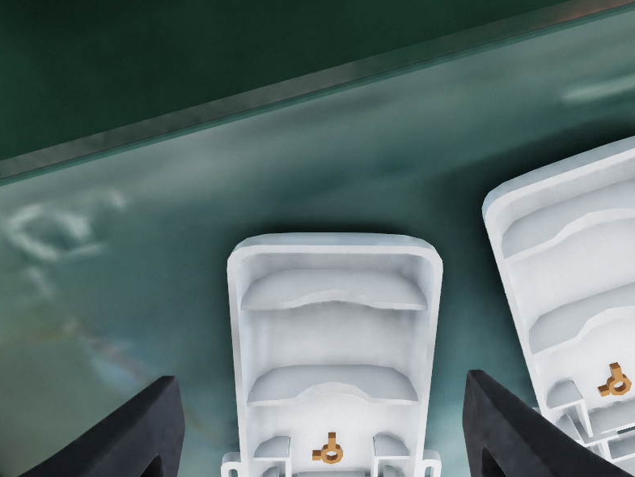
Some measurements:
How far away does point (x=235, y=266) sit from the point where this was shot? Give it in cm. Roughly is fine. Around 11 centimeters.
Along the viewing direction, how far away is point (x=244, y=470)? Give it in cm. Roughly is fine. Around 14 centimeters.
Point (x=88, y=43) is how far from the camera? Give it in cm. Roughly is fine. Around 82 centimeters.
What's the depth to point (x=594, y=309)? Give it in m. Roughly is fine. Around 0.12 meters.
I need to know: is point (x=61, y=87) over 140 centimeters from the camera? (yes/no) No.
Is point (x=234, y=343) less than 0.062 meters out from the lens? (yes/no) No.
